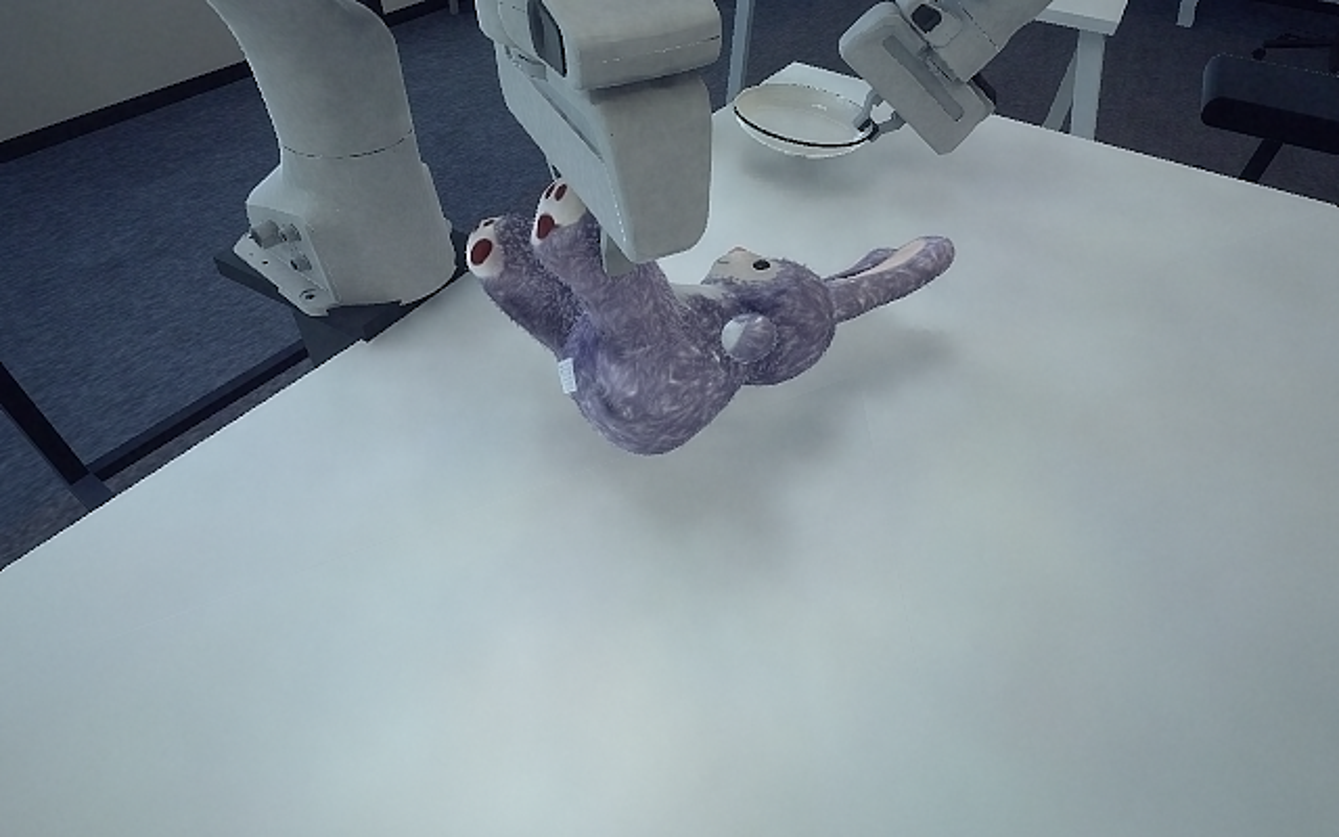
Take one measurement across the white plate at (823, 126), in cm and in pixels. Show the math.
Physical size ≈ 17.7 cm
Edges: (732, 110), (874, 133)
Apparent size = √((874 − 732)² + (133 − 110)²) = 144 px
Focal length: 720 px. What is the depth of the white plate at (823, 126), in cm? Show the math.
Distance from the camera = focal length × physical size ÷ apparent size = 720 × 17.7 ÷ 144 = 88.5 cm
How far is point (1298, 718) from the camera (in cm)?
45.1
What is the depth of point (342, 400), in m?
0.605
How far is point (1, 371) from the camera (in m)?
1.141
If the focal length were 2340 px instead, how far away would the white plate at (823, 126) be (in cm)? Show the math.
Distance from the camera = focal length × physical size ÷ apparent size = 2340 × 17.7 ÷ 144 = 287.6 cm
